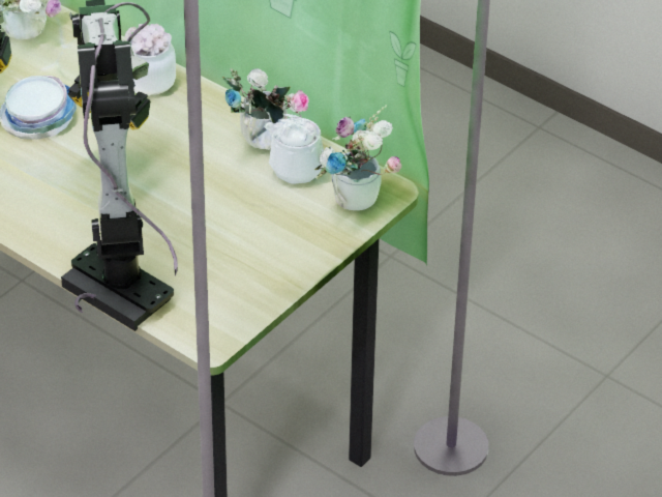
Operator: The blue saucer @ x=70, y=108 — depth? Tell me briefly.
Robot: Looks like 4.49 metres.
Operator: Depth to the spot at x=127, y=395, please. Tell me briefly.
Robot: The camera is 4.98 metres from the spot at x=127, y=395.
Operator: I need the actual distance from the white marbled pot @ x=350, y=196 to the spot at x=524, y=291, not the on-screen one. Tell me briefly.
Robot: About 1.05 metres.
Operator: At what distance from the camera does the spot at x=600, y=209 appear? Tell me briefly.
Robot: 5.44 metres or so.
